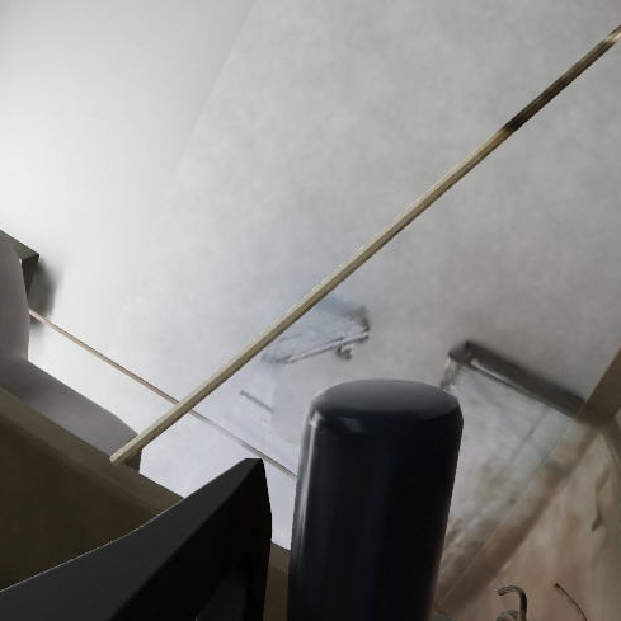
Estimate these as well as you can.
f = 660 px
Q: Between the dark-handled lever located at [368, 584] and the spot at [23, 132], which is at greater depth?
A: the spot at [23, 132]
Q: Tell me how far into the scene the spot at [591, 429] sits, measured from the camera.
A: 1.23 m
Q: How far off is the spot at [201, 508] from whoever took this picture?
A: 0.07 m
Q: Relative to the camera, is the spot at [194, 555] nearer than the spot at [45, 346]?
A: yes
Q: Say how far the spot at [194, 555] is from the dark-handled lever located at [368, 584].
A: 0.02 m
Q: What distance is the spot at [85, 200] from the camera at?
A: 1.33 m
